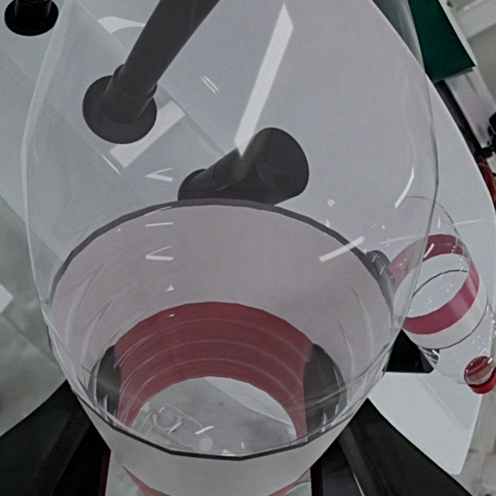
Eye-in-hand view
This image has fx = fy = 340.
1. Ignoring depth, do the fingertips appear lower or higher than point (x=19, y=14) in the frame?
In the frame, the fingertips appear lower than point (x=19, y=14).
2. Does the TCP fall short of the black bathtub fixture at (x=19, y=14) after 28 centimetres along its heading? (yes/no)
No
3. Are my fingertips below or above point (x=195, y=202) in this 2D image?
The fingertips appear below point (x=195, y=202) in the 2D image.
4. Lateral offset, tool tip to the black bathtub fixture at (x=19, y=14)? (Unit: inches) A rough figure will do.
That's 6 inches to the left.
